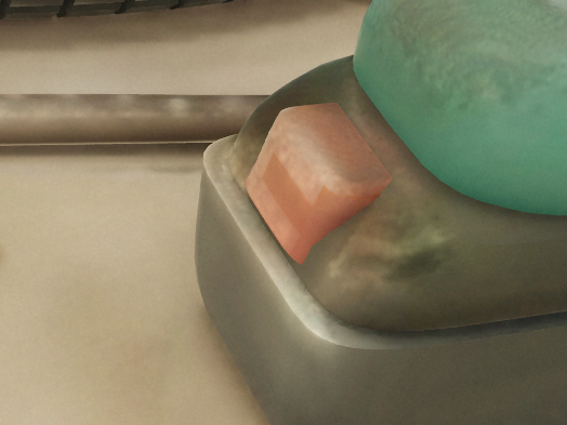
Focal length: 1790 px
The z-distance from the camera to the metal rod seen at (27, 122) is 413mm.
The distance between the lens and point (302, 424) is 326mm.
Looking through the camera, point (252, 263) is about 333mm away.
